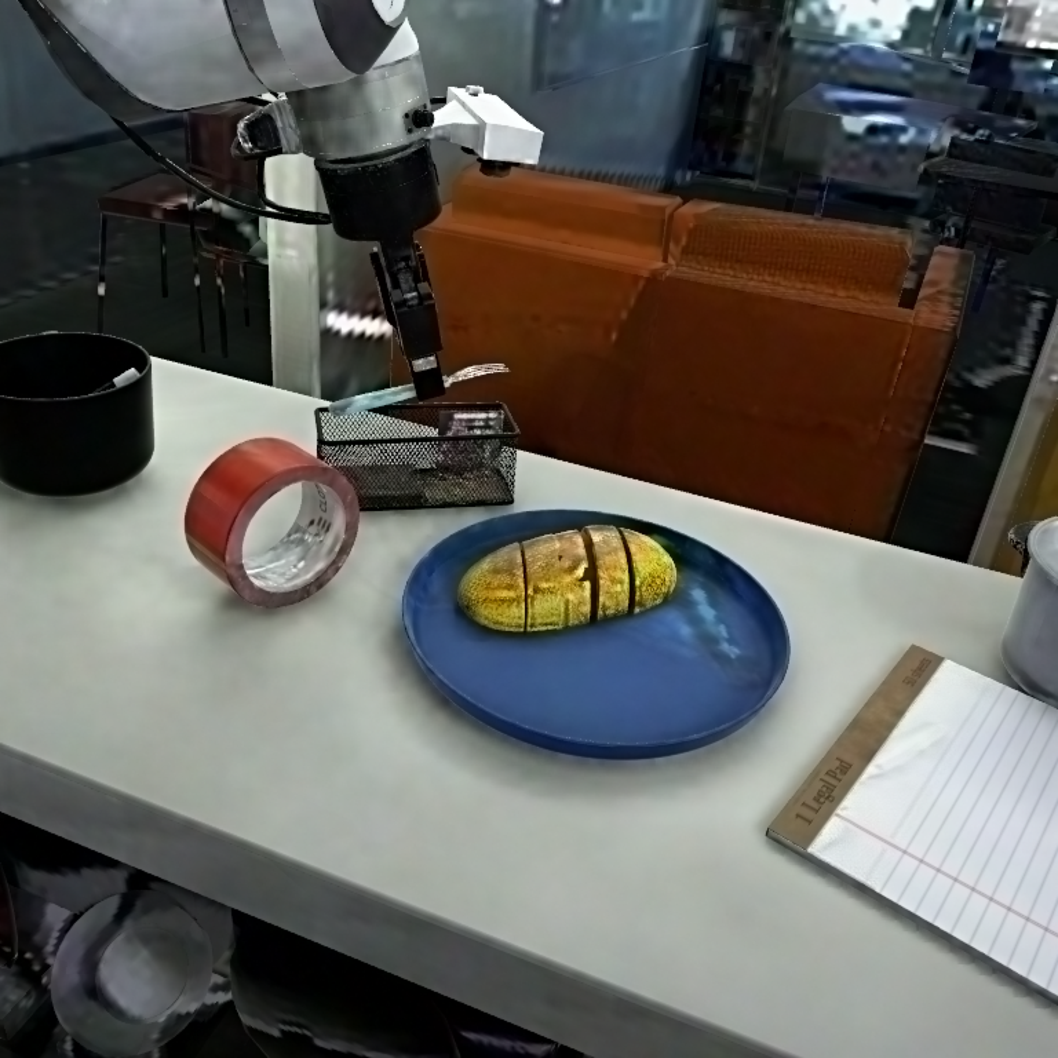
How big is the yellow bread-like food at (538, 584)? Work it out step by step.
True span ≈ 15.2 cm
Opposite edges: (458, 601), (670, 557)
Span in pixels = √((670 − 458)² + (601 − 557)²) = 217 px
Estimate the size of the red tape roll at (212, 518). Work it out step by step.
True span ≈ 10.9 cm
Opposite edges: (206, 467), (337, 572)
Span in pixels = √((337 − 206)² + (572 − 467)²) = 168 px
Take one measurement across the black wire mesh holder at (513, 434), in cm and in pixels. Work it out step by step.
True span ≈ 8.5 cm
Opposite edges: (416, 403), (420, 509)
Span in pixels = √((420 − 416)² + (509 − 403)²) = 106 px
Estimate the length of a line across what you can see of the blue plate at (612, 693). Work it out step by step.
True span ≈ 24.7 cm
Opposite edges: (402, 599), (786, 669)
Span in pixels = √((786 − 402)² + (669 − 599)²) = 390 px
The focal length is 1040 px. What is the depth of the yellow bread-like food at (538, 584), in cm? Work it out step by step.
Depth = focal length × true span ÷ span in pixels = 1040 × 15.2 ÷ 217 = 72.8 cm
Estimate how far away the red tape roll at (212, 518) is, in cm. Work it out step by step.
Depth = focal length × true span ÷ span in pixels = 1040 × 10.9 ÷ 168 = 67.5 cm
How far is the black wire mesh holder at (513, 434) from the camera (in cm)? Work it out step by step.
Depth = focal length × true span ÷ span in pixels = 1040 × 8.5 ÷ 106 = 83.4 cm
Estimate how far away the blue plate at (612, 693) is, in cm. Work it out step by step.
Depth = focal length × true span ÷ span in pixels = 1040 × 24.7 ÷ 390 = 65.9 cm
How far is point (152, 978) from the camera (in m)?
0.739
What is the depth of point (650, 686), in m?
0.629
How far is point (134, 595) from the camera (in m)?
0.668
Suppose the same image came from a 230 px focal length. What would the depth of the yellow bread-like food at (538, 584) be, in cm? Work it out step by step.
Depth = focal length × true span ÷ span in pixels = 230 × 15.2 ÷ 217 = 16.1 cm
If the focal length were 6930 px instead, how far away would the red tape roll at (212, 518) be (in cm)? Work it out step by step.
Depth = focal length × true span ÷ span in pixels = 6930 × 10.9 ÷ 168 = 449.6 cm
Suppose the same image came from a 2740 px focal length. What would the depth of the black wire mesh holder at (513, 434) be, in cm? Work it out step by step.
Depth = focal length × true span ÷ span in pixels = 2740 × 8.5 ÷ 106 = 219.7 cm
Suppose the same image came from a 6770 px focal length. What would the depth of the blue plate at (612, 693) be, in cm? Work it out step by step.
Depth = focal length × true span ÷ span in pixels = 6770 × 24.7 ÷ 390 = 428.8 cm
